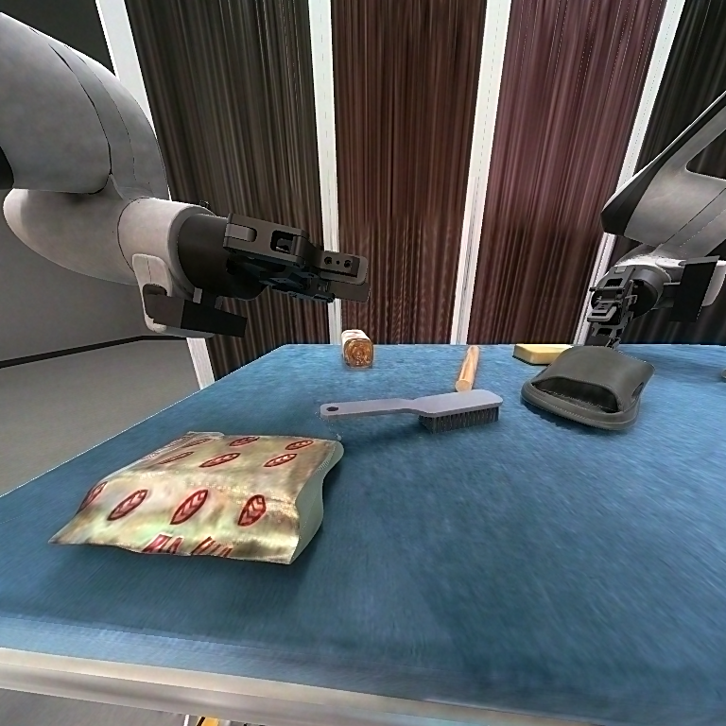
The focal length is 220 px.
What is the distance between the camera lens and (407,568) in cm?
12.6

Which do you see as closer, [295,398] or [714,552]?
[714,552]

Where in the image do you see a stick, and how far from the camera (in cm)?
(463,374), 34.6 cm

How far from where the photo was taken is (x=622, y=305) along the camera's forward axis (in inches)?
12.94

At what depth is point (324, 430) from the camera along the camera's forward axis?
254mm

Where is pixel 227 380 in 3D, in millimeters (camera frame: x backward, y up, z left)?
(-406, -32, 248)

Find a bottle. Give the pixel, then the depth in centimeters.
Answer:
[357,345], 44.4 centimeters

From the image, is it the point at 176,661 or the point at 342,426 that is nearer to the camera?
the point at 176,661

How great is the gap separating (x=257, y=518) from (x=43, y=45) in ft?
1.107

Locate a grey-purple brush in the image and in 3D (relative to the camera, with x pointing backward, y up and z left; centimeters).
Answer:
(452, 408), at (-23.8, -4.9, -9.6)

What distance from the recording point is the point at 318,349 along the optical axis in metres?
0.618

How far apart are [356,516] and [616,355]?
1.239 feet

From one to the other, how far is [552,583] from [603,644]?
0.072ft

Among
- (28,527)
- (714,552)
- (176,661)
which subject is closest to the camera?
(176,661)

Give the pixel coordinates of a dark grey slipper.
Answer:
[621,378]

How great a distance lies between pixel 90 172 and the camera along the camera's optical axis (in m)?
0.179

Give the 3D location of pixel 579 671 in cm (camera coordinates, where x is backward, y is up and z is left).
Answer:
(-9.2, -12.7, -8.9)

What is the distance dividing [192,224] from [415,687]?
331mm

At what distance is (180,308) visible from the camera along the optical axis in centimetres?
18.8

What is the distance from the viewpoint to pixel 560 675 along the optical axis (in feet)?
0.300

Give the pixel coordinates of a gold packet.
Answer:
(222, 494)

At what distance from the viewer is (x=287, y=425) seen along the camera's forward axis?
26.3 centimetres
